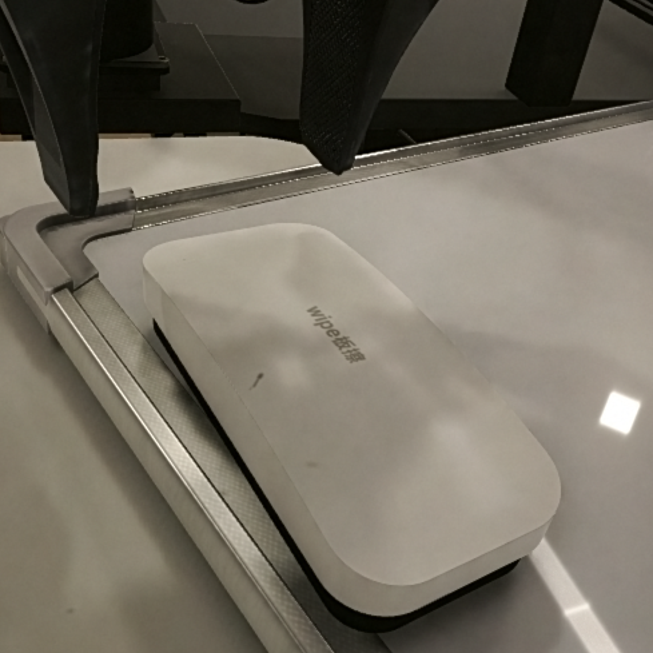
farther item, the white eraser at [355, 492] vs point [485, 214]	point [485, 214]
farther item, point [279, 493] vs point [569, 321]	point [569, 321]
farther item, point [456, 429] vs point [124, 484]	point [124, 484]
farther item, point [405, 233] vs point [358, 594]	point [405, 233]
